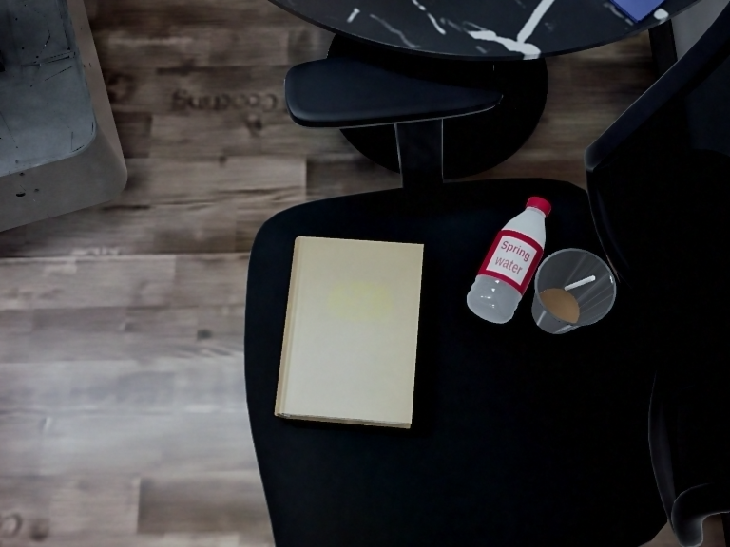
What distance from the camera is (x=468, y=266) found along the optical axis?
43.08 inches

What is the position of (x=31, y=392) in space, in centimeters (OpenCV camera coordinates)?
(-58.6, 21.0, 148.2)

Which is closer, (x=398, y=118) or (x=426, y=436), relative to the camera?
(x=398, y=118)

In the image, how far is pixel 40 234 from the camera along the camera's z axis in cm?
157.5

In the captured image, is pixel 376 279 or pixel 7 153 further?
pixel 7 153

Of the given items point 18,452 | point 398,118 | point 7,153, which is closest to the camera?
point 398,118

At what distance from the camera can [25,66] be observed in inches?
55.07

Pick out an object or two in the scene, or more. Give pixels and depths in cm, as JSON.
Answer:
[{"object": "clear drink cup", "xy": [580, 300], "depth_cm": 106.6}, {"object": "water bottle", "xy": [514, 277], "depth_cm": 102.6}, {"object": "tan book", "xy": [342, 288], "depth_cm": 103.9}]

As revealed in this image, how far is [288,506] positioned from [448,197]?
447 mm

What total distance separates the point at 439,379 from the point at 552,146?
29.52 inches

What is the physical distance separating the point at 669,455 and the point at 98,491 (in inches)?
36.86

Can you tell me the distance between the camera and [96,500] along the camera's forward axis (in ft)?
4.673

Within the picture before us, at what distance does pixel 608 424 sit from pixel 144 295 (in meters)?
0.878

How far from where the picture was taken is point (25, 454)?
1448 millimetres

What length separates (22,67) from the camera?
1400 millimetres

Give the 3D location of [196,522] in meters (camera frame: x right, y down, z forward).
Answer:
(-0.283, 0.419, 1.414)

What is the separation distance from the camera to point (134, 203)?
159.5 centimetres

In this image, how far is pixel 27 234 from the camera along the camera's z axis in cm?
157.5
